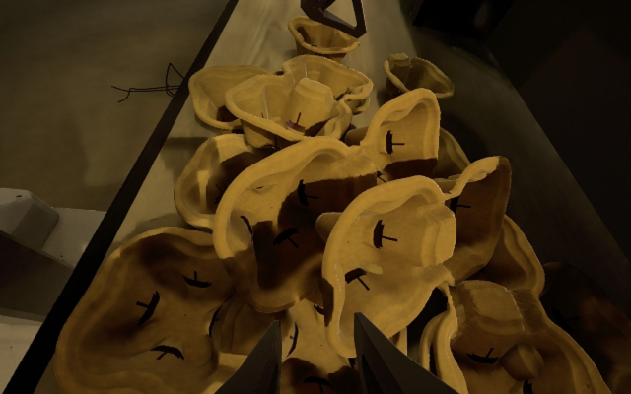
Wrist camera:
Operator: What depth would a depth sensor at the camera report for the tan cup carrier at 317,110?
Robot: The tan cup carrier at 317,110 sits 264 mm from the camera.
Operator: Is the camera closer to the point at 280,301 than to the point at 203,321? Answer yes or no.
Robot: Yes.
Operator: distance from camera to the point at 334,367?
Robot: The depth of the point at 334,367 is 200 mm.
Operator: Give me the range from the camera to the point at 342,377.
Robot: From the viewpoint of this photo, the point at 342,377 is 198 mm away.
